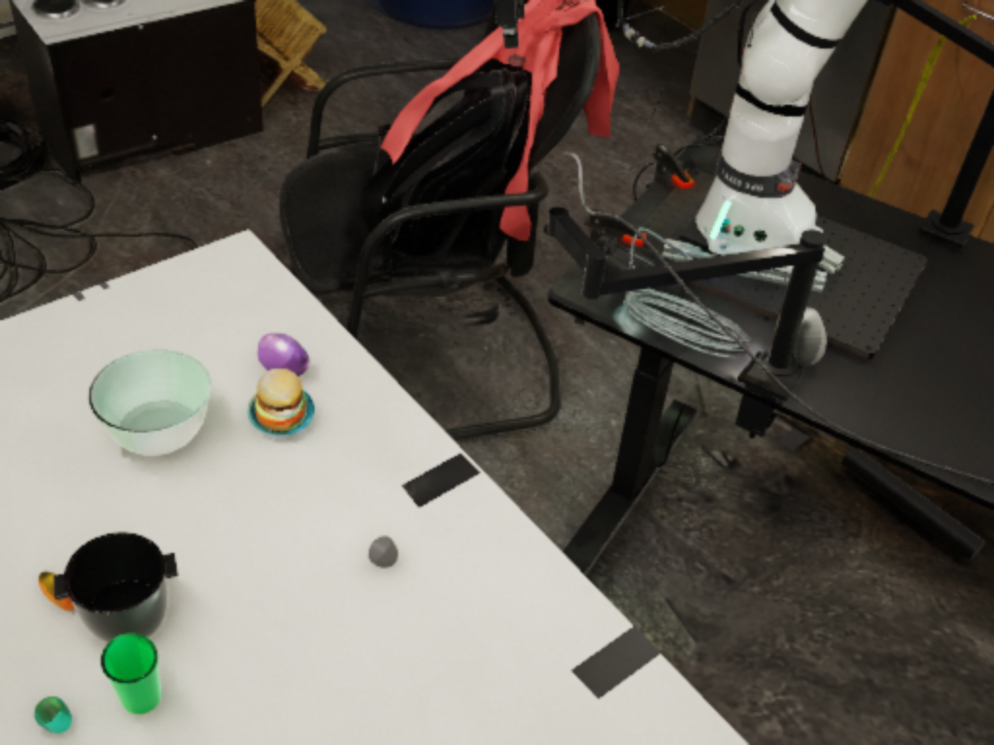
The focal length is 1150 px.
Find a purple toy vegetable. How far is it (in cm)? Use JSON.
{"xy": [280, 357], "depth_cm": 167.9}
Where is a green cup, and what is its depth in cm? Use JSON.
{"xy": [138, 691], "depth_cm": 127.4}
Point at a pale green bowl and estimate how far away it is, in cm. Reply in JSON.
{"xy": [158, 416], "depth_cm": 164.1}
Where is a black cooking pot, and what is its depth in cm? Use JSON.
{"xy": [121, 561], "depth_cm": 142.4}
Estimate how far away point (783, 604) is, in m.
2.451
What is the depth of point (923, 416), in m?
1.740
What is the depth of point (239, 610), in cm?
142.3
